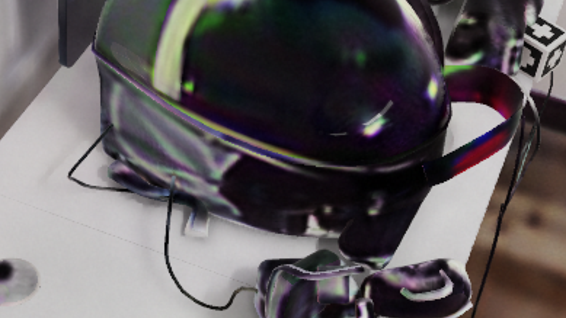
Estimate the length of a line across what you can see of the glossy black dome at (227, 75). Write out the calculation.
Actual span ≈ 44.5 cm
Opposite edges: (100, 13), (443, 181)
Span in the image = √((443 - 100)² + (181 - 13)²) = 382 px
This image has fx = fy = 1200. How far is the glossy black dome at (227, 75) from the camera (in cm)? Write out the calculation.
Depth = focal length × actual span / span in the image = 1200 × 44.5 / 382 = 139.8 cm
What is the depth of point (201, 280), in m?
1.416
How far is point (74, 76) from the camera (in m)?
1.622
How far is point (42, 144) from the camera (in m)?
1.529
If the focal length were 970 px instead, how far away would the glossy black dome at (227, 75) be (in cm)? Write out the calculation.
Depth = focal length × actual span / span in the image = 970 × 44.5 / 382 = 113.0 cm
